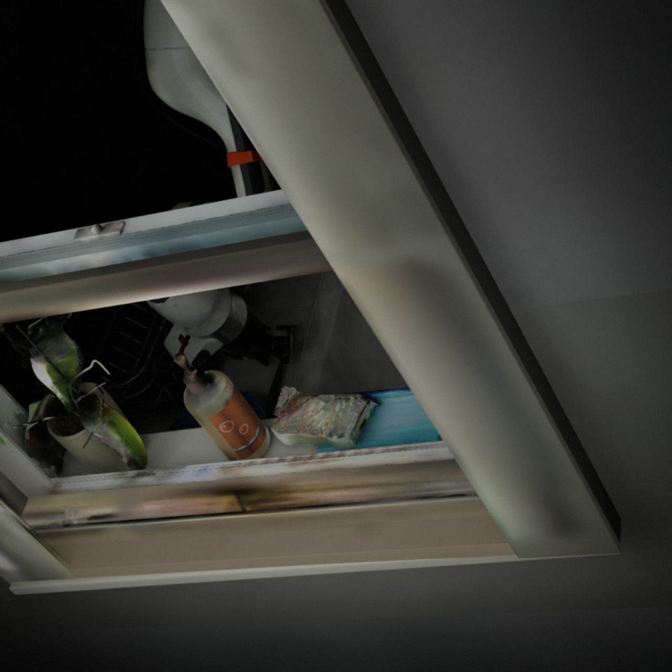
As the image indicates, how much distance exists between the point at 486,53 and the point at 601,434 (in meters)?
0.48

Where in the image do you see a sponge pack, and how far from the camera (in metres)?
[322, 425], 1.725 metres

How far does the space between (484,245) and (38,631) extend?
3.592 feet

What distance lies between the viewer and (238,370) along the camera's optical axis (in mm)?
2289

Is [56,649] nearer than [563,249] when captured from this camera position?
No

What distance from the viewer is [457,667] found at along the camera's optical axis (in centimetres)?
185.6

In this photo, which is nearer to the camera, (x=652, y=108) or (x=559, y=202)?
(x=652, y=108)

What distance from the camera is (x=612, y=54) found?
1025 millimetres

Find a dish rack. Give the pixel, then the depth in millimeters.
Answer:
(159, 369), 2183 millimeters

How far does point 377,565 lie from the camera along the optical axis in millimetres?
1602

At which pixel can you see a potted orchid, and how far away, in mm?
[101,430], 1767 mm

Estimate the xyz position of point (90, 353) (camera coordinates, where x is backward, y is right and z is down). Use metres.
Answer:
(-2.443, -0.416, 0.029)

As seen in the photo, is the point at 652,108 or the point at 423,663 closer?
the point at 652,108

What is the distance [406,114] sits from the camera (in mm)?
1110

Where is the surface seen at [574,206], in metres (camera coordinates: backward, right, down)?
(-1.153, 0.190, -0.104)

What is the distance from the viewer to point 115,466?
1.84 meters

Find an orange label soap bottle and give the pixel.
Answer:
(243,440)

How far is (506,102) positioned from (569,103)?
4.7 cm

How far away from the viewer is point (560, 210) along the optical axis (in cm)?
116.0

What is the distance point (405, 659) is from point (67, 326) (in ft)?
3.15

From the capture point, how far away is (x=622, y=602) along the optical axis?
1642 millimetres
